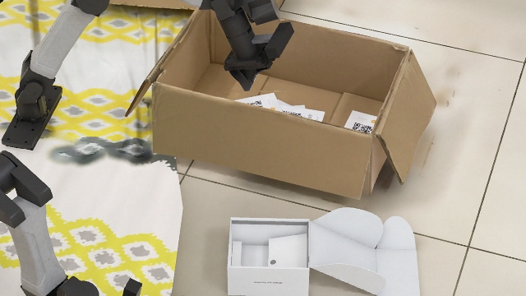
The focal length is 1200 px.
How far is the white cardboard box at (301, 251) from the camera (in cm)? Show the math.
True size ≈ 36.9 cm
Edges: (228, 251), (416, 251)
Size in the image = 416 - 228 = 188 px
Distance = focal length · true size / size in the image = 1200 · 36.9 / 188 = 235.5 cm
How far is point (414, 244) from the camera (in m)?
2.35
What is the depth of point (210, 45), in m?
2.73
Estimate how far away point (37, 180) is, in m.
2.00
